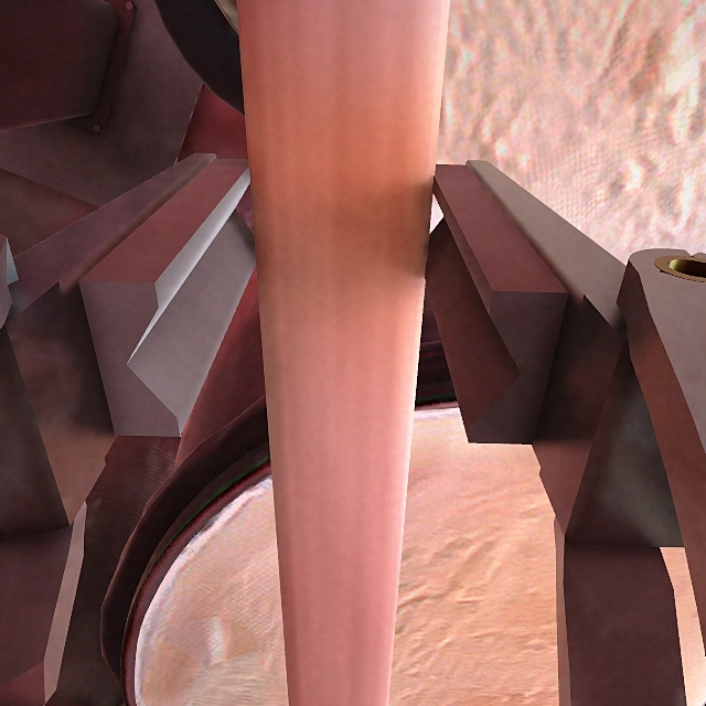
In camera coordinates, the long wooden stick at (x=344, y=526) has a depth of 0.139 metres.
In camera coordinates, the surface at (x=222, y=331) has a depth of 0.085 metres.
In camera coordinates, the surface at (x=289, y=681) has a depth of 0.175 metres.
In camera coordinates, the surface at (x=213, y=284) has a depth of 0.088 metres.
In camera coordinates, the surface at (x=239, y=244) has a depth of 0.106 metres.
